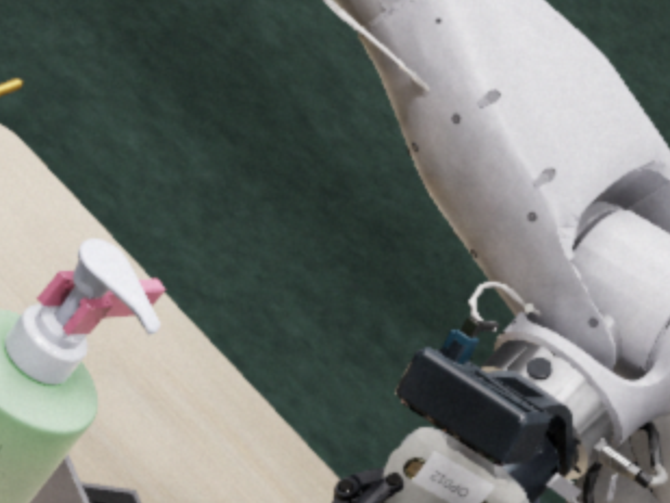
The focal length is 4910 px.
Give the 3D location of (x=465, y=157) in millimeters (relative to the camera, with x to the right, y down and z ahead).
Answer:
(65, -47, 2470)

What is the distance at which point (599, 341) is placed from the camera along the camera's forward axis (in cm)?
246.9

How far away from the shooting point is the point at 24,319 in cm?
225.3

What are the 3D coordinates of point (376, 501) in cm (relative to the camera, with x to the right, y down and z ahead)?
(2.0, 12.4, 242.6)

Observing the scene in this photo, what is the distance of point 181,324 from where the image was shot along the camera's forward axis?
2726 millimetres

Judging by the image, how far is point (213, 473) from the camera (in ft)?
8.666

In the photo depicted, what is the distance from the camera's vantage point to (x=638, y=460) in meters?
2.690

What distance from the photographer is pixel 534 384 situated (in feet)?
7.941

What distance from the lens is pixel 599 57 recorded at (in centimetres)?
250.8

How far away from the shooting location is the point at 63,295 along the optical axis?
7.390ft

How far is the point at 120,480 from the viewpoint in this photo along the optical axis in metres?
2.588
